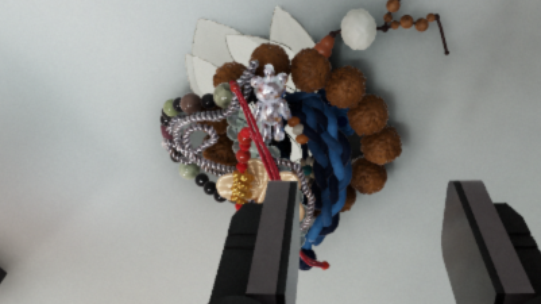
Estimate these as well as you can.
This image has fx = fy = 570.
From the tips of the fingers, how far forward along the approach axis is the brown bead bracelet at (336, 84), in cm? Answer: The brown bead bracelet at (336, 84) is 12.8 centimeters ahead.
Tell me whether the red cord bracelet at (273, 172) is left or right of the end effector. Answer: That's left.
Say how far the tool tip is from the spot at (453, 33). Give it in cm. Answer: I'd put it at 15.2 centimeters.
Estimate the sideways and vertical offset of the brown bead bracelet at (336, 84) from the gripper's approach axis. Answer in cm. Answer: The alignment correction needed for the brown bead bracelet at (336, 84) in the end effector's frame is 0.6 centimeters left and 2.2 centimeters down.
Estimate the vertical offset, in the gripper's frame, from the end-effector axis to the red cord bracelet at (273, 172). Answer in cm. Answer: The gripper's vertical error to the red cord bracelet at (273, 172), expressed in its own frame, is 3.6 centimeters down.
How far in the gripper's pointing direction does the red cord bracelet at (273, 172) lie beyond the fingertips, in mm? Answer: Around 78 millimeters forward.
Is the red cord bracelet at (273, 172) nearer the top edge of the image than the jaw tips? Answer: Yes.
